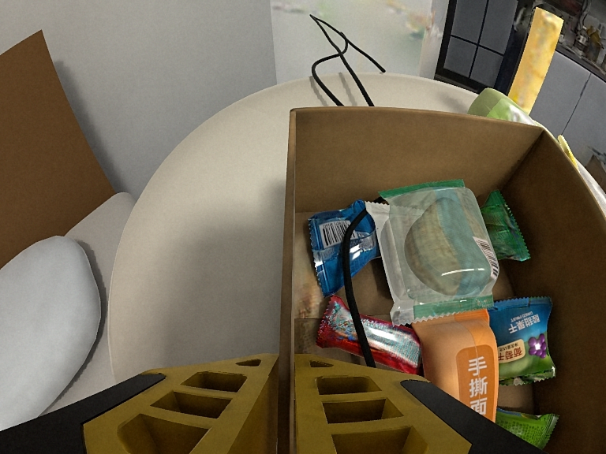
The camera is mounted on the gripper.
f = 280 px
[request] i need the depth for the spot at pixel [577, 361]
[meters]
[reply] The camera is 0.079m from the spot at pixel [577, 361].
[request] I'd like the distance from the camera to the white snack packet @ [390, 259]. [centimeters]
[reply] Approximately 13.5cm.
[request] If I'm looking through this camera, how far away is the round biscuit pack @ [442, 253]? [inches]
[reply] 4.3in.
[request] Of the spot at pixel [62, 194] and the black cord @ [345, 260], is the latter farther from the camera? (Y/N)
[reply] N
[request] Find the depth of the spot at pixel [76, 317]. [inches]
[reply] I'd say 12.8in.
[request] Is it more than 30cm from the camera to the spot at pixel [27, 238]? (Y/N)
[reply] Y
